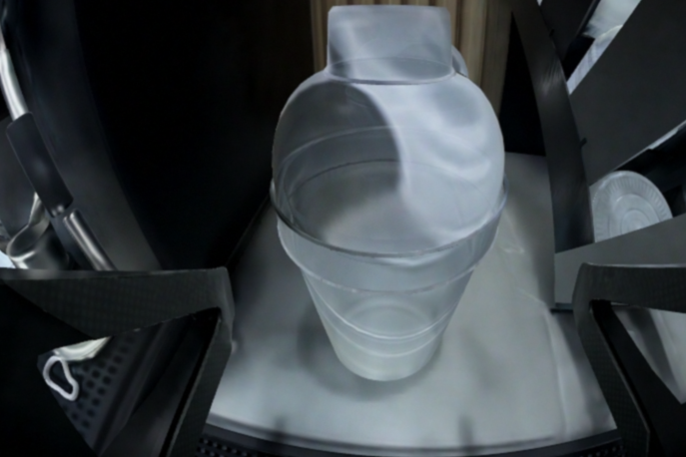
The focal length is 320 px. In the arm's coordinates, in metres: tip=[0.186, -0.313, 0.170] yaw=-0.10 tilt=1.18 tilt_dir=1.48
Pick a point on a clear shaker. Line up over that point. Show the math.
Clear shaker: at (397, 305)
Spot straight below the gripper: (392, 426)
Offset right in the picture: about 0.000 m
Offset up in the picture: about 0.021 m
Picture right, in the arm's axes = (cos(yaw), sin(yaw)) = (cos(-0.10), sin(-0.10)) = (0.995, -0.100)
Picture up, in the arm's axes = (-sin(yaw), cos(yaw)) = (0.100, 0.995)
Move = offset right * picture right + offset up * picture up = 0.000 * (0.995, -0.100) + 0.021 * (0.100, 0.995) = (0.002, 0.021) m
Goal = tip + move = (0.186, -0.313) + (0.002, 0.021) = (0.188, -0.292) m
Distance to move = sqrt(0.002^2 + 0.021^2) = 0.021 m
Already lined up (within 0.02 m)? 0.021 >= 0.02, so no
